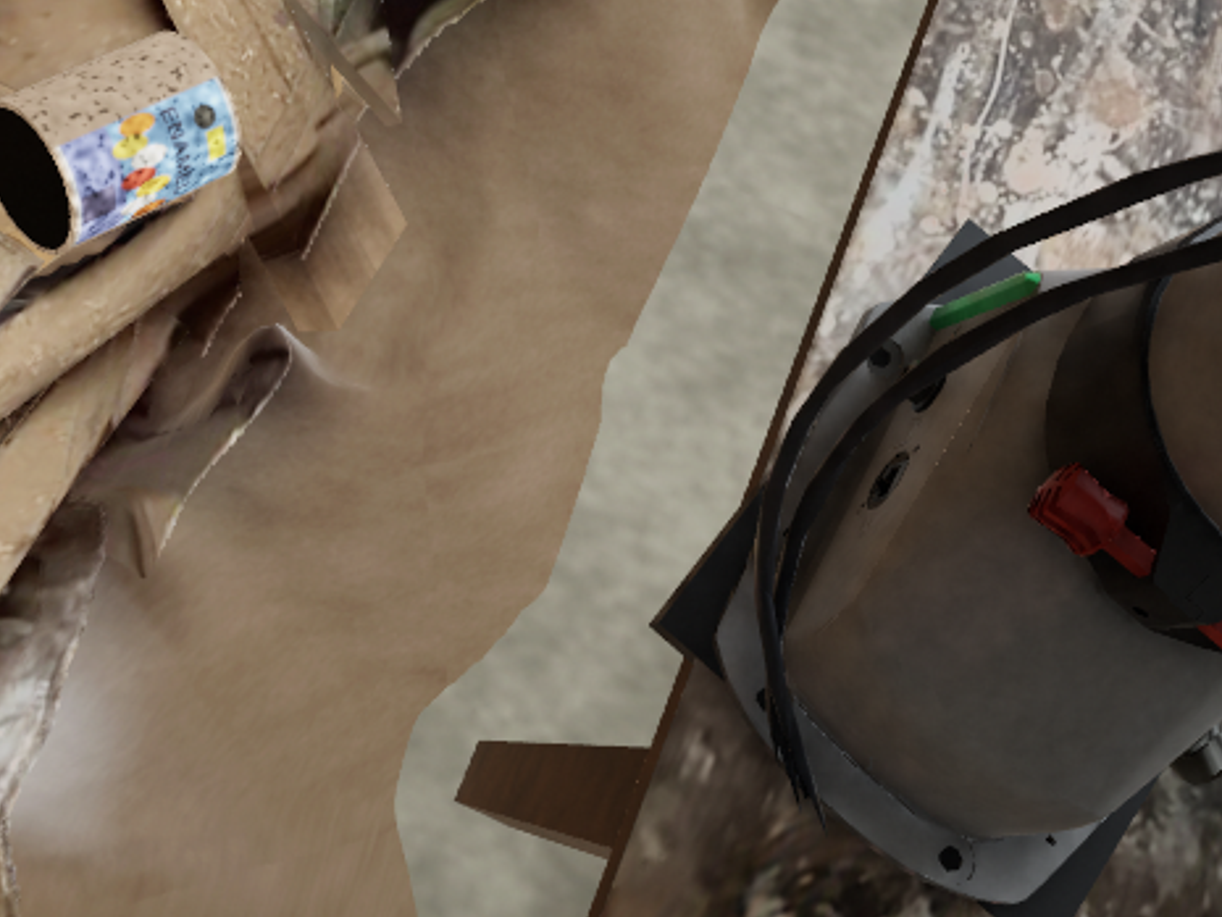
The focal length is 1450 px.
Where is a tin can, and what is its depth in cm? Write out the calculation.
Position in the image: (122, 156)
Edge pixels: (76, 65), (145, 215)
Size in the image = √((145 - 76)² + (215 - 65)²) = 165 px
Physical size ≈ 10.2 cm
Distance from the camera = focal length · physical size / size in the image = 1450 · 10.2 / 165 = 89.6 cm
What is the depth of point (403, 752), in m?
1.138
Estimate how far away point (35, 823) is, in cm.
83.8
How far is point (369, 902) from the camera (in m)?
1.049
